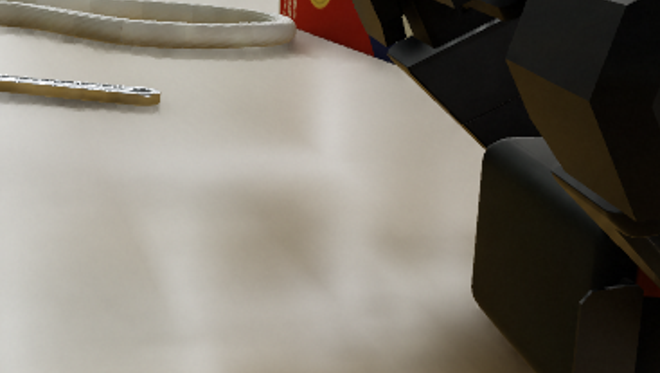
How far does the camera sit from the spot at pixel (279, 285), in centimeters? 29.1 cm
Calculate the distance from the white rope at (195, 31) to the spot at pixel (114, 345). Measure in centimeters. 44.0 cm
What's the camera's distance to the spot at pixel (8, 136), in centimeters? 44.1 cm
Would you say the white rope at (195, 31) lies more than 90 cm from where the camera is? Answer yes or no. no
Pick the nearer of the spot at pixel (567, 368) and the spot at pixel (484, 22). the spot at pixel (567, 368)
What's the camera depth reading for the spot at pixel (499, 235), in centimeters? 25.5 cm
